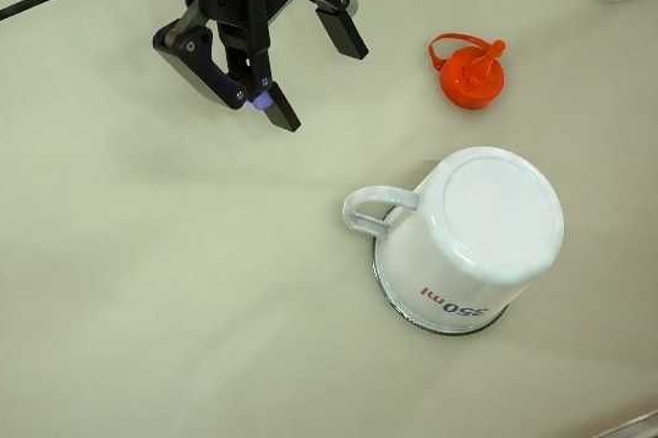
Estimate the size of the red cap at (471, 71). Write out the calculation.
Actual size ~ 4.4 cm
Edges: (437, 70), (503, 73)
Apparent size = sqrt((503 - 437)**2 + (73 - 70)**2) = 66 px
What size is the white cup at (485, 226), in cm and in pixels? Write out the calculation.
Actual size ~ 12.4 cm
Edges: (376, 281), (555, 192)
Apparent size = sqrt((555 - 376)**2 + (281 - 192)**2) = 200 px
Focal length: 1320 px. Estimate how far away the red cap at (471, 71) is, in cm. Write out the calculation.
Depth = focal length * actual size / apparent size = 1320 * 4.4 / 66 = 88.0 cm
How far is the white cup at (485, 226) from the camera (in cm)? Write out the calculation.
Depth = focal length * actual size / apparent size = 1320 * 12.4 / 200 = 81.8 cm
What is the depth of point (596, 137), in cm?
91.4
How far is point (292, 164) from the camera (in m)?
0.846
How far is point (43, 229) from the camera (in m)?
0.786
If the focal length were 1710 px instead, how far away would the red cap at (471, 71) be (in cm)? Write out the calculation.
Depth = focal length * actual size / apparent size = 1710 * 4.4 / 66 = 114.0 cm
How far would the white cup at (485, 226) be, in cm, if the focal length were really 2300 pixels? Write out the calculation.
Depth = focal length * actual size / apparent size = 2300 * 12.4 / 200 = 142.6 cm
